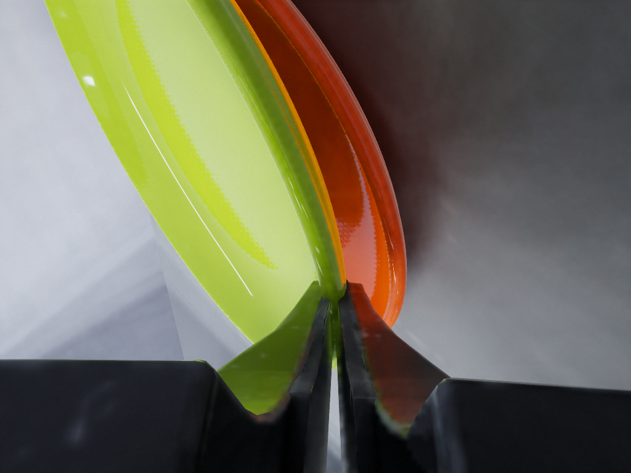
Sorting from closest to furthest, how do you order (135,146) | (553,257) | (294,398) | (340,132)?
(294,398), (553,257), (340,132), (135,146)

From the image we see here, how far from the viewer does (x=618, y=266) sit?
125 mm

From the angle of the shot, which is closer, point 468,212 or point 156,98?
point 468,212

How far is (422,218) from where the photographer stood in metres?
0.167

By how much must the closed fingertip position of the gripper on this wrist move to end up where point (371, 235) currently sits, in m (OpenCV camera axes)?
(0.011, -0.008, 0.033)

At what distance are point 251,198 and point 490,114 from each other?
0.252 feet

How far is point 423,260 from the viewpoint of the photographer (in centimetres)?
17.9

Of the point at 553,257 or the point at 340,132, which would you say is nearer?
the point at 553,257

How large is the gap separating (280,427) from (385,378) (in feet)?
0.078

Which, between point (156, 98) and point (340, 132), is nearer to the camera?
point (340, 132)

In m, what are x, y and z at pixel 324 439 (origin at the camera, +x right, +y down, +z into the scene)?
(0.002, 0.039, 0.121)

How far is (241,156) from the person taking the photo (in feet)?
0.550

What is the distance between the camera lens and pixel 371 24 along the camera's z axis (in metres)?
0.138

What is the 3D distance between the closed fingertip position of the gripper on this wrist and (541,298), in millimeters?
50

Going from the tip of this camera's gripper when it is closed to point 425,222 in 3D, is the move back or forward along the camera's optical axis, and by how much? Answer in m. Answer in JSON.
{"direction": "forward", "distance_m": 0.022}

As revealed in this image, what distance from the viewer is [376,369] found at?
0.091 metres

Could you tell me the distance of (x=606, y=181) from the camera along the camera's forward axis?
11.5 cm

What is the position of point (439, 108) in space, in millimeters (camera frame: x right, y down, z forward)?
(27, -28, 137)

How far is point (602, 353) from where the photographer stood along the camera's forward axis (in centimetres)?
14.4

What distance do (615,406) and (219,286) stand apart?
0.665ft

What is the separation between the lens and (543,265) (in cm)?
14.2

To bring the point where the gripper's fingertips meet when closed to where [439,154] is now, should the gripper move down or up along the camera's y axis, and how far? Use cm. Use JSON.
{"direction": "up", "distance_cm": 2.7}

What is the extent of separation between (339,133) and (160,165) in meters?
0.098

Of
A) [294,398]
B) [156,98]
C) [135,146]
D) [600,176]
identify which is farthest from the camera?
[135,146]

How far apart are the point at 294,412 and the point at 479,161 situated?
3.21 inches

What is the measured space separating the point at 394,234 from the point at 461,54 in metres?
0.042

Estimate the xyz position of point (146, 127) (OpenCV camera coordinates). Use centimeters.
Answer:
(-6.2, -4.0, 22.8)
